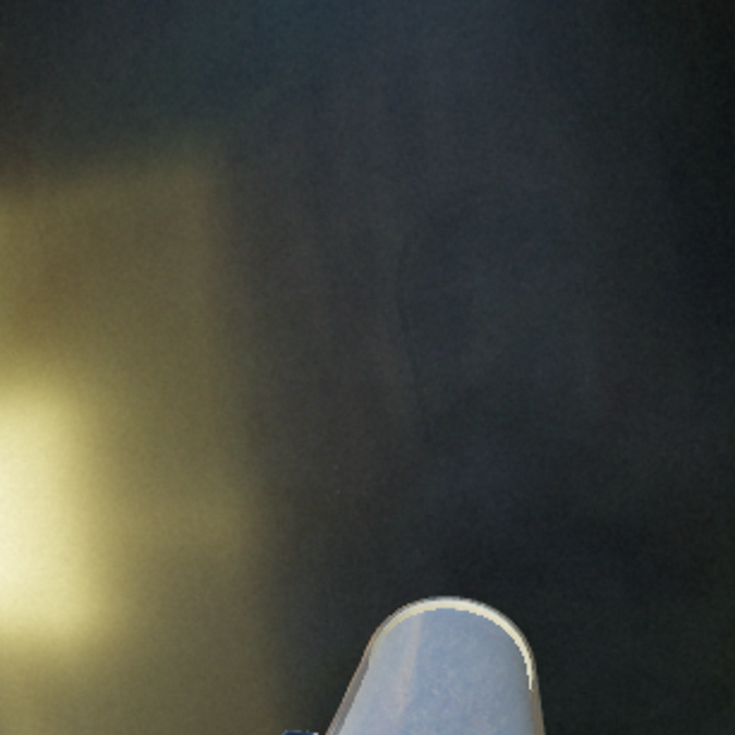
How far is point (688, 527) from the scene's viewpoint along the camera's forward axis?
0.205 meters

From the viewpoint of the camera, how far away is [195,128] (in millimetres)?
238

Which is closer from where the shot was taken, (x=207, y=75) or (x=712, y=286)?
(x=712, y=286)

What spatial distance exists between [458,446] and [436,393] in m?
0.018

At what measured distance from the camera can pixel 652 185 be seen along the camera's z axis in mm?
206

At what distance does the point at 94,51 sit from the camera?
0.248 m

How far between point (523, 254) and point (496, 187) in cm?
2.4

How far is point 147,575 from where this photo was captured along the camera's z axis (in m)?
0.244

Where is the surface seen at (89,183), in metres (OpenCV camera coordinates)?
(-0.108, -0.067, 0.248)

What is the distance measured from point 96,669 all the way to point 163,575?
0.058 m

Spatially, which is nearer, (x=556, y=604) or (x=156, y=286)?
(x=556, y=604)

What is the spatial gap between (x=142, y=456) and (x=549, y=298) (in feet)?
0.498

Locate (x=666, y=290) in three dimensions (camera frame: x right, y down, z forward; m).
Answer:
(0.095, -0.023, 0.206)

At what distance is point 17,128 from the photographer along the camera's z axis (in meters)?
0.256

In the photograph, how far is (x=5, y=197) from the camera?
0.842 feet

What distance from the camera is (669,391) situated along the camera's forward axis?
206 mm
